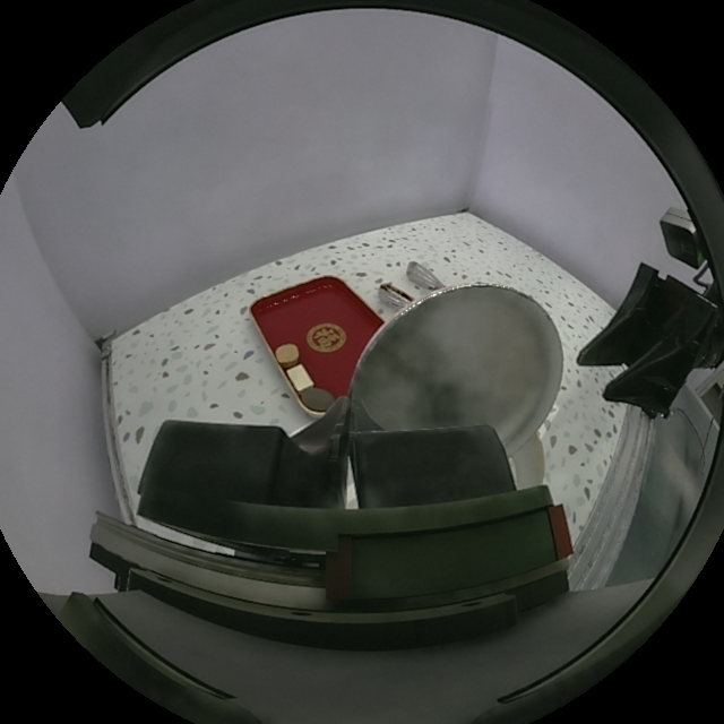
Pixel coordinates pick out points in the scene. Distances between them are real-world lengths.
Question: Find the distance between the spot at (645, 234) and the spot at (526, 292). Tell me briefly.
Answer: The distance is about 45.7 centimetres.

Question: How far does the spot at (526, 292) lie from the point of view of this shot? Tell me briefly.
Answer: Somewhere near 53.0 centimetres.

Question: Please report the distance between the lens and the spot at (292, 405). Tell me briefly.
Answer: 32.4 centimetres, roughly.

Question: Estimate how far from the lens the spot at (118, 390) is. Tell me briefly.
Answer: 30.6 centimetres or so.

Question: Not the pixel distance, the real one: how far is the spot at (118, 390) from the spot at (162, 136)? Tell me briefly.
Answer: My estimate is 40.8 centimetres.

